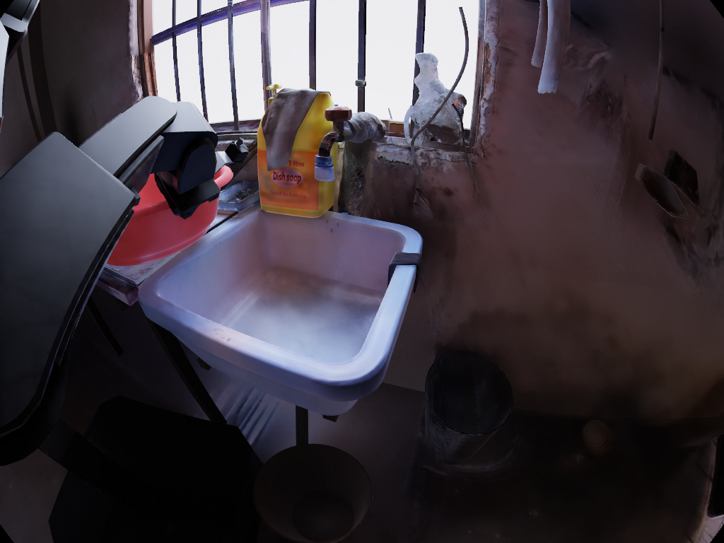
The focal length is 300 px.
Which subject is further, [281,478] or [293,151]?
[281,478]

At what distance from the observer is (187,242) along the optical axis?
48.0cm

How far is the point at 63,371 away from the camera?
90 mm

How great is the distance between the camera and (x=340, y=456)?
65.4 centimetres

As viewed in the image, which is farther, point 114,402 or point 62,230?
point 114,402

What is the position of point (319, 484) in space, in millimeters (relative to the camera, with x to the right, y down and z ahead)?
(-128, 651, 766)

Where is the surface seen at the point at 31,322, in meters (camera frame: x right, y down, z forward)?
(-0.141, 0.022, 0.073)

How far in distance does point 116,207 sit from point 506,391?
97.6cm

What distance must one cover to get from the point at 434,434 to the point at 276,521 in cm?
50.7

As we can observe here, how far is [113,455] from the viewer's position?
0.57m

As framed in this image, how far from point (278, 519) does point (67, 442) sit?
544 mm

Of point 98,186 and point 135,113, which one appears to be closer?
point 98,186

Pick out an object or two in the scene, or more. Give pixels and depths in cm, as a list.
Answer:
- bucket (318, 511): 72.9 cm
- grey cable (426, 124): 59.8 cm
- long pale strip (552, 64): 33.6 cm
- grey brown rag (281, 114): 59.7 cm

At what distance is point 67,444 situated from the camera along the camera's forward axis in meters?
0.30

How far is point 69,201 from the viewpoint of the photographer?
0.11m

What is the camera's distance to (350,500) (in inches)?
29.32

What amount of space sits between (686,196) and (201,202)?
91.1 centimetres

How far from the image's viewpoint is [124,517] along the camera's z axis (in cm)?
43.1
